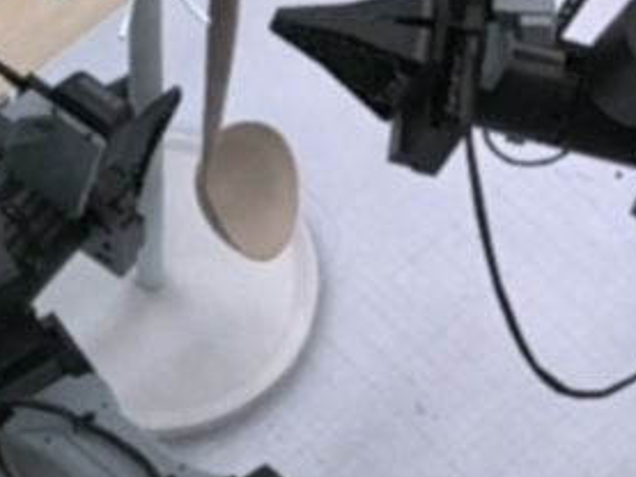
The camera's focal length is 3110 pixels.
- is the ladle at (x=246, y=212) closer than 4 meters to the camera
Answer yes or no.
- yes
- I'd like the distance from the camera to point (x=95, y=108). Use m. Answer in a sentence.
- From where the picture was taken, point (x=95, y=108) is about 1.65 meters away.
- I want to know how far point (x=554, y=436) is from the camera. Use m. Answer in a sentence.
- Seen from the camera, point (x=554, y=436) lies at a depth of 1.96 meters.
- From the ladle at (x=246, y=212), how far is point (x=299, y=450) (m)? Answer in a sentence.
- The actual distance between the ladle at (x=246, y=212) and point (x=299, y=450) is close to 0.17 meters.
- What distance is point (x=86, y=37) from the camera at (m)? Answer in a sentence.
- Point (x=86, y=37) sits 2.06 meters from the camera.
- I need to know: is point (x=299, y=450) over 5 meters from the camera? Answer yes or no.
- no
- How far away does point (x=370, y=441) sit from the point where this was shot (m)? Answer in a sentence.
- Point (x=370, y=441) lies at roughly 1.95 meters from the camera.
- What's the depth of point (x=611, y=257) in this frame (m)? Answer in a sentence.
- The distance from the camera to point (x=611, y=257) comes out to 2.01 meters.
